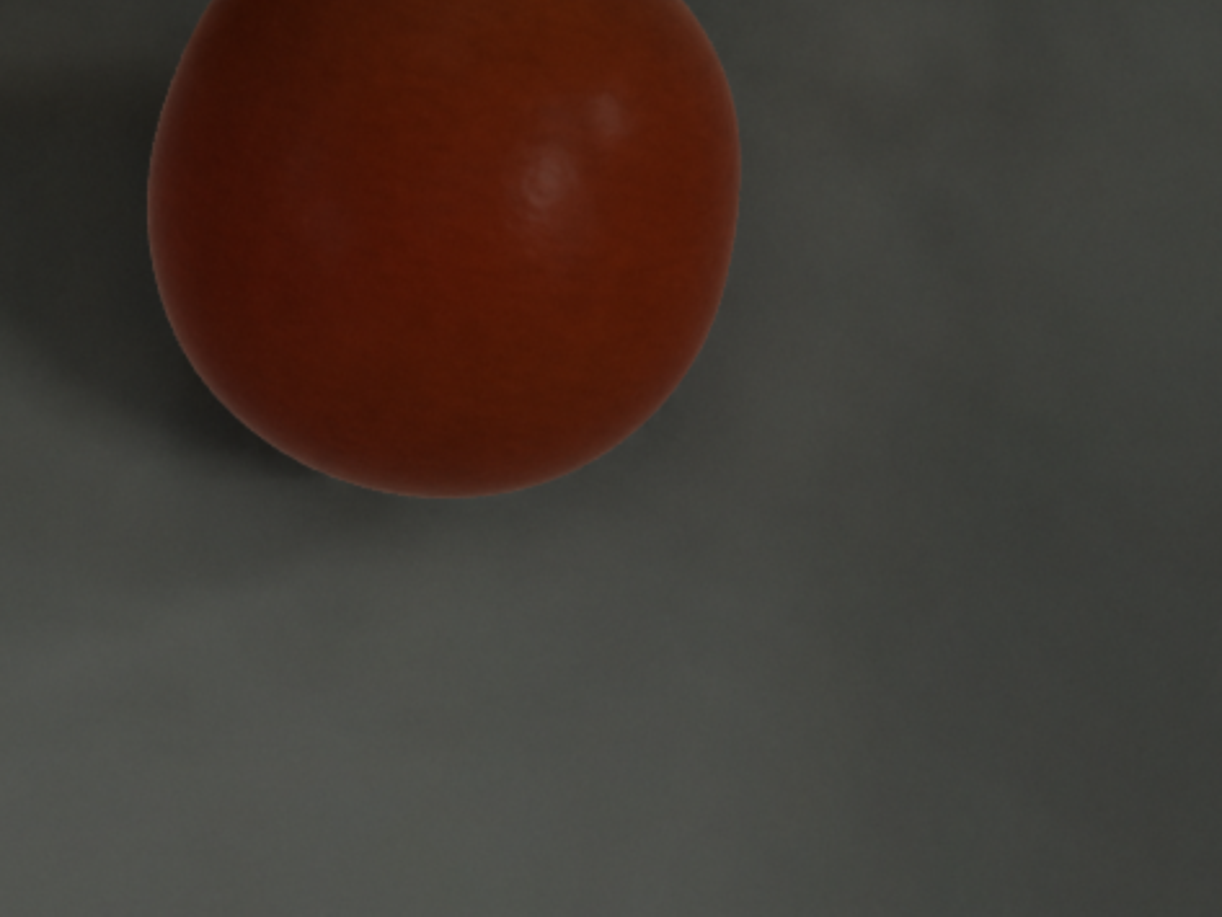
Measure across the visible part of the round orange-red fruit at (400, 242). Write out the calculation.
True size ≈ 7.3 cm
Edges: (149, 242), (733, 242)
Size in the image = 733 − 149 = 584 px
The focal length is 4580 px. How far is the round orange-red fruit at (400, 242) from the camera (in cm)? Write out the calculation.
Depth = focal length × true size ÷ size in the image = 4580 × 7.3 ÷ 584 = 57.2 cm
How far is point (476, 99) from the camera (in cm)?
55.0
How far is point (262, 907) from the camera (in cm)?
59.7
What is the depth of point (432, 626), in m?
0.61
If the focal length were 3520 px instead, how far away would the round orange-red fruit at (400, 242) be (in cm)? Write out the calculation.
Depth = focal length × true size ÷ size in the image = 3520 × 7.3 ÷ 584 = 44.0 cm
